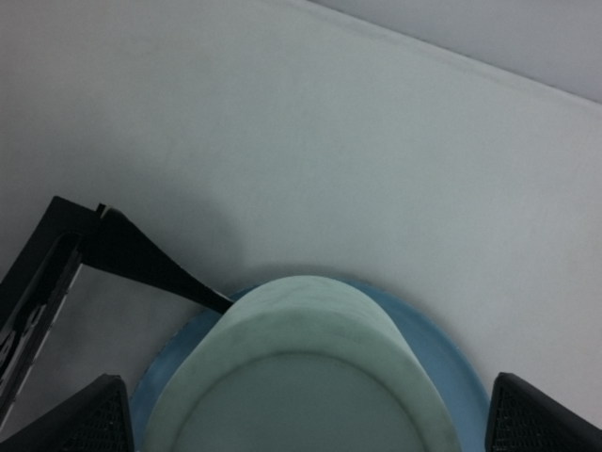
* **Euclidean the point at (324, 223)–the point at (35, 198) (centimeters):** 15
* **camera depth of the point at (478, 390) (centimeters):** 19
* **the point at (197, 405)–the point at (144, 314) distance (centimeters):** 15
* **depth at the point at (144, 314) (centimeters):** 20
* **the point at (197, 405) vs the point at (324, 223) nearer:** point at (197, 405)
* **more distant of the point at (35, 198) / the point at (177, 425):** point at (35, 198)
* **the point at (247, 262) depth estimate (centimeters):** 21
